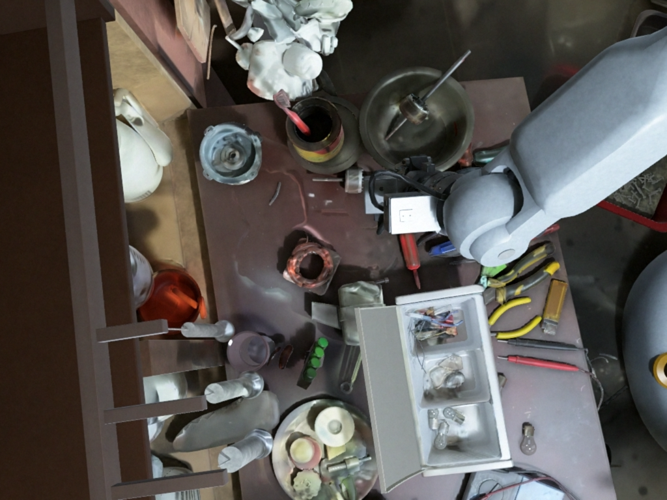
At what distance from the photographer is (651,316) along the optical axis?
4.545ft

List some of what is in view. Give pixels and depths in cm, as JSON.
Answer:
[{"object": "red screwdriver", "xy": [407, 247], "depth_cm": 111.9}, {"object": "grey motor housing cover", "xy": [230, 144], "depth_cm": 114.3}, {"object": "motor rotor", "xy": [352, 184], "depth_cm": 112.2}, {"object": "black test probe", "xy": [535, 344], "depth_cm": 109.7}]

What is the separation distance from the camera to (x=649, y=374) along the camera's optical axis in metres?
1.384

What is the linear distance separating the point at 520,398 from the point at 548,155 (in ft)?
1.846

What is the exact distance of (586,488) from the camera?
1075mm

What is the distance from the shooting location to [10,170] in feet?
2.775

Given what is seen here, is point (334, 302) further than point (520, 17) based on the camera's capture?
No

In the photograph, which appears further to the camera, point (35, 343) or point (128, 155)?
point (128, 155)

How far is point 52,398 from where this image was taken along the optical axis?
0.805 m

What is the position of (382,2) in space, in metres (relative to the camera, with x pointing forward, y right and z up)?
(1.752, 0.125, 0.629)

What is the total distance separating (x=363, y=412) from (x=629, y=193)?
886 mm

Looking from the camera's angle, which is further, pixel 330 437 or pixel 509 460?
pixel 330 437

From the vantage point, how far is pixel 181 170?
1244mm

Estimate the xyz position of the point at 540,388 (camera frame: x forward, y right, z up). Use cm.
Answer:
(110.0, 33.0, -22.1)

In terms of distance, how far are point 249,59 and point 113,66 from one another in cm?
20.4

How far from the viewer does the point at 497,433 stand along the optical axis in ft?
3.293

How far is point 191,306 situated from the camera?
3.890 feet

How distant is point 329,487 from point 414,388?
0.214m
